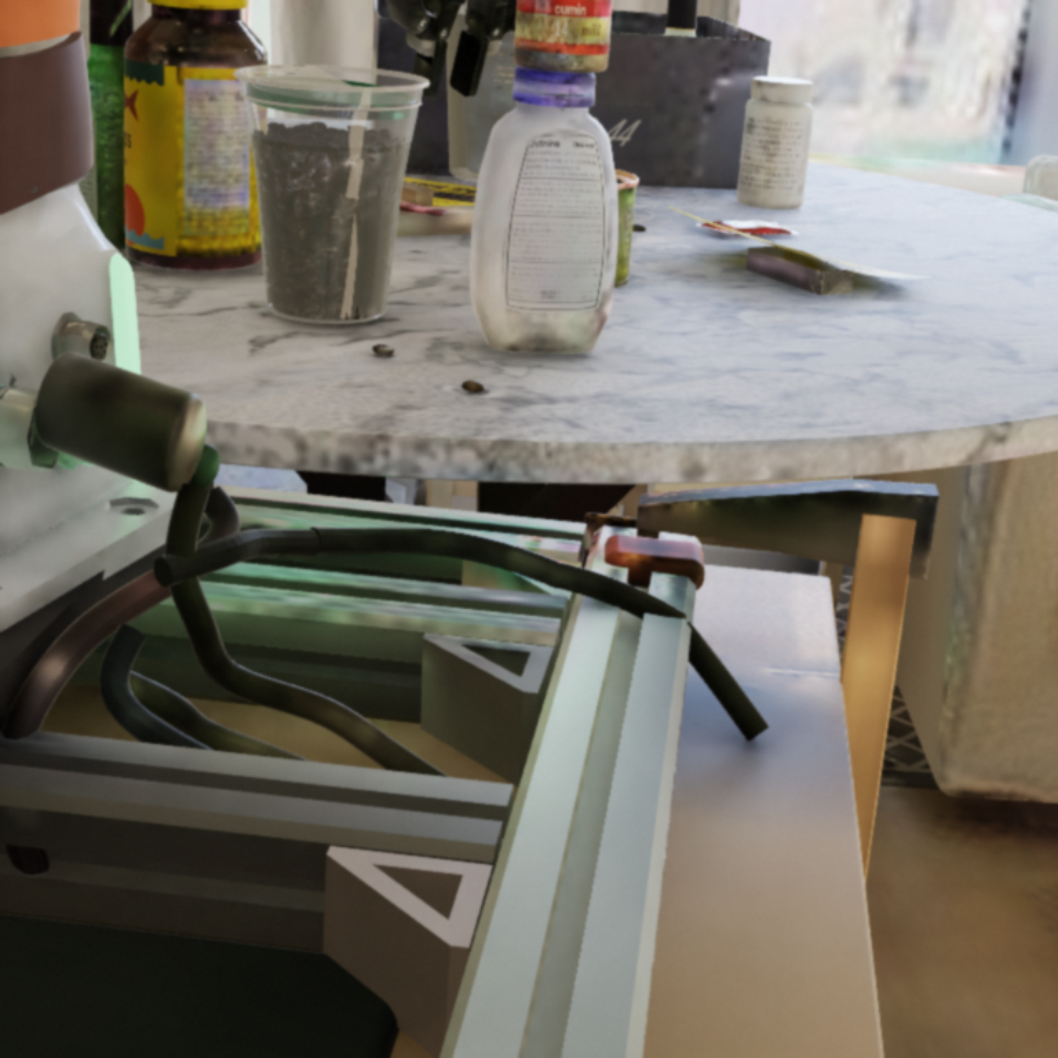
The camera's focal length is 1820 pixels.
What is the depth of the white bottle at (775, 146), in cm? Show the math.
Physical size ≈ 7.9 cm
Edges: (769, 209), (780, 102)
Size in the image = √((780 − 769)² + (209 − 102)²) = 108 px
Distance = focal length × physical size ÷ size in the image = 1820 × 7.9 ÷ 108 = 133.1 cm
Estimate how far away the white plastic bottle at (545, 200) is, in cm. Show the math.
Physical size ≈ 11.9 cm
Edges: (539, 352), (550, 106)
Size in the image = √((550 − 539)² + (352 − 106)²) = 246 px
Distance = focal length × physical size ÷ size in the image = 1820 × 11.9 ÷ 246 = 88.0 cm
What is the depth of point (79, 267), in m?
0.539
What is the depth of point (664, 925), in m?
0.460
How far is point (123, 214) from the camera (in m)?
1.077
